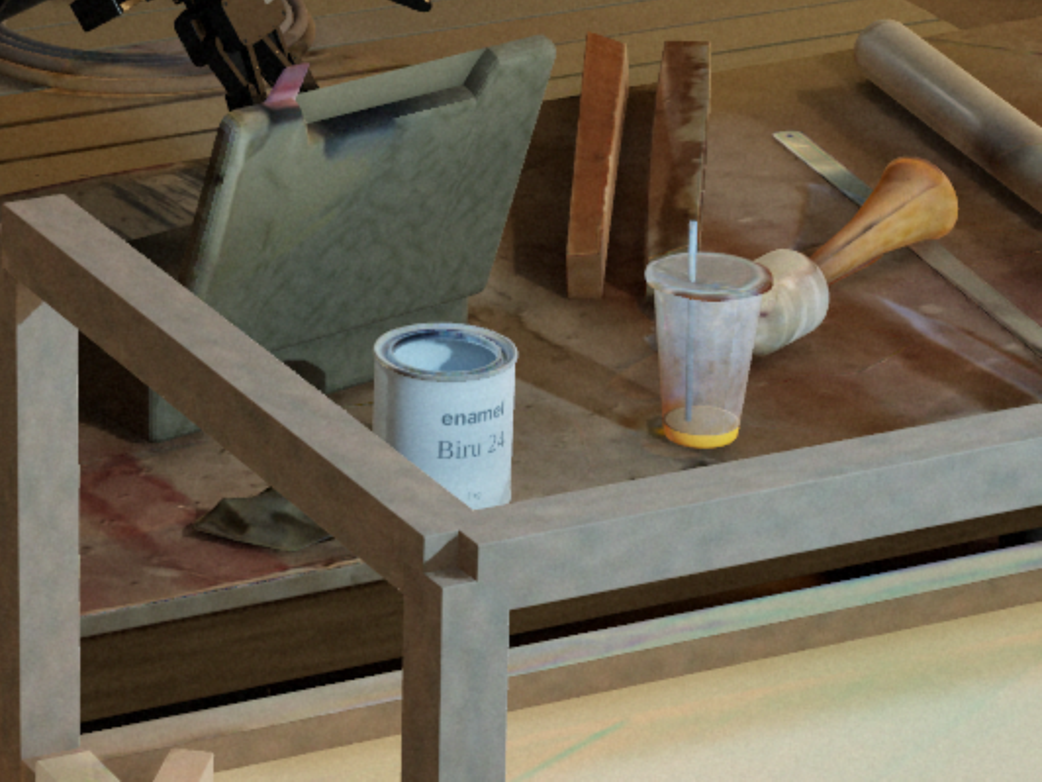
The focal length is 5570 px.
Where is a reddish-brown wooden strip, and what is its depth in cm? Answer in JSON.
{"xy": [584, 232], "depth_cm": 471.4}
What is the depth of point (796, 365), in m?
4.558
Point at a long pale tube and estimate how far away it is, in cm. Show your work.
Position in the image: (984, 122)
Opposite edges: (941, 134), (981, 84)
Size in the image = √((981 − 941)² + (134 − 84)²) = 64 px
Actual size ≈ 5.8 cm
Depth = focal length × actual size ÷ size in the image = 5570 × 5.8 ÷ 64 = 504.8 cm
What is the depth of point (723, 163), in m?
5.000
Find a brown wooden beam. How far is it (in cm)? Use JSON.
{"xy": [688, 153], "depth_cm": 487.4}
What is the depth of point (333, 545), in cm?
420.1
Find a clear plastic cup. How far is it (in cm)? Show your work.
Position in the image: (696, 373)
Opposite edges: (670, 440), (715, 253)
Size in the image = √((715 − 670)² + (440 − 253)²) = 192 px
Actual size ≈ 15.3 cm
Depth = focal length × actual size ÷ size in the image = 5570 × 15.3 ÷ 192 = 443.9 cm
